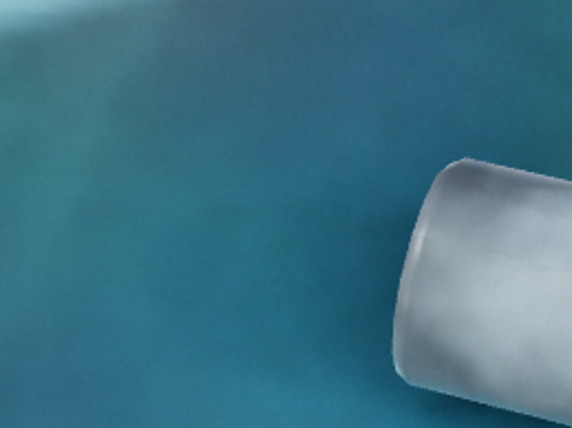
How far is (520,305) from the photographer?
0.182 m

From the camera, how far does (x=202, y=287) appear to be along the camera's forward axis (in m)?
0.209

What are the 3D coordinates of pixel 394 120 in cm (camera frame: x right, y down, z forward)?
(1.2, -1.0, 22.1)

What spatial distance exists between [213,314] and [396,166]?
0.026 metres

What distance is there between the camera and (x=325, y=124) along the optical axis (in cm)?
22.1

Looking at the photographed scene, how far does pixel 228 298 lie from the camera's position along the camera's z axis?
0.682 feet

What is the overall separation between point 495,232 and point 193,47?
0.187 feet

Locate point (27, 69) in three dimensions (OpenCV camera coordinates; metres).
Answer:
(-0.029, -0.016, 0.229)

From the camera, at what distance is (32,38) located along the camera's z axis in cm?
23.2

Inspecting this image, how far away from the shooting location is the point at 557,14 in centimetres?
22.8

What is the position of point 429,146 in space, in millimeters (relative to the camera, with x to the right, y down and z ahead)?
(15, -7, 218)

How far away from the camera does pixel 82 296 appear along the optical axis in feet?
0.687

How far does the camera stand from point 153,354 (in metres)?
0.204

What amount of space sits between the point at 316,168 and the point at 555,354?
0.044 m

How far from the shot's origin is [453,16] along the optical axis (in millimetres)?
229
